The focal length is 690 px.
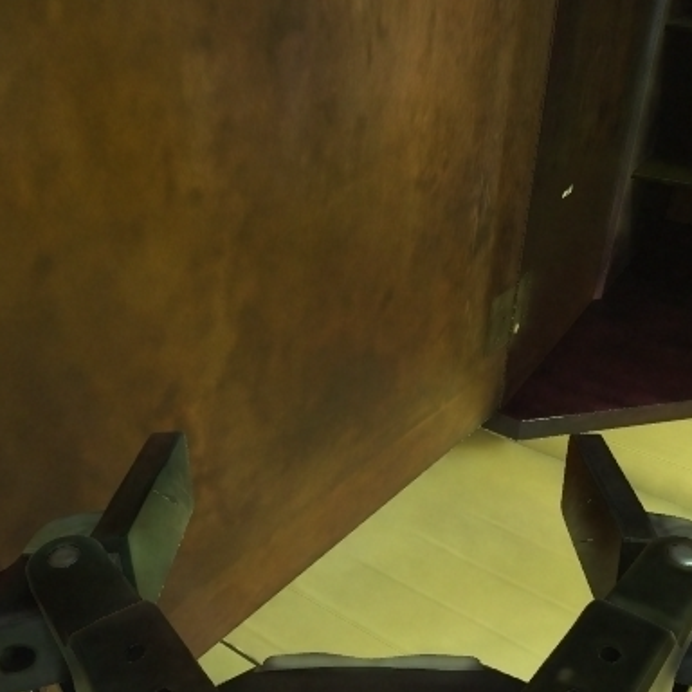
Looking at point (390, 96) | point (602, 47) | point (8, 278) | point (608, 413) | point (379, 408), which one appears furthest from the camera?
point (608, 413)

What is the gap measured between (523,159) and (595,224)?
0.21 meters

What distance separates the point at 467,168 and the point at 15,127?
227 mm

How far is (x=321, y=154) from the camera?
271 millimetres

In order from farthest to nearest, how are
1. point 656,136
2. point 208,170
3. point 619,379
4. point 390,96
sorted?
point 656,136 > point 619,379 > point 390,96 > point 208,170

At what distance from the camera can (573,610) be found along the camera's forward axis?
88.6 centimetres

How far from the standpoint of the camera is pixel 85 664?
3.47 inches

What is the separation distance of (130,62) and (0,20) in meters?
0.04

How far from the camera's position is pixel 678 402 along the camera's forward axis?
511 millimetres

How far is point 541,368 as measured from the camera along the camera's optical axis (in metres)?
0.55

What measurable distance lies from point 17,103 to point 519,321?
1.183ft

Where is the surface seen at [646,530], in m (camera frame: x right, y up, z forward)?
(0.053, -0.032, 0.118)

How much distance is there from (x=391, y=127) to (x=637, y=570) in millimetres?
233

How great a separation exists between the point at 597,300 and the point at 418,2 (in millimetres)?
438

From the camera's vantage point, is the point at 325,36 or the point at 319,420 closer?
the point at 325,36

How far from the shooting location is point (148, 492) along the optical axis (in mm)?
131

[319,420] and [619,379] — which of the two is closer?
[319,420]

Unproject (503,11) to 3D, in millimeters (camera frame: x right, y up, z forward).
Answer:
(76, 160, 326)

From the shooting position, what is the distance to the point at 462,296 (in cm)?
39.7

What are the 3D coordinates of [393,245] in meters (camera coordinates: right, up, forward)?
(0.023, 0.048, 0.329)

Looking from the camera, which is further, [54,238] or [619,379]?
[619,379]

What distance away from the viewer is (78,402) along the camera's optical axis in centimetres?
23.1

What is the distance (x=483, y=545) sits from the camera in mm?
983
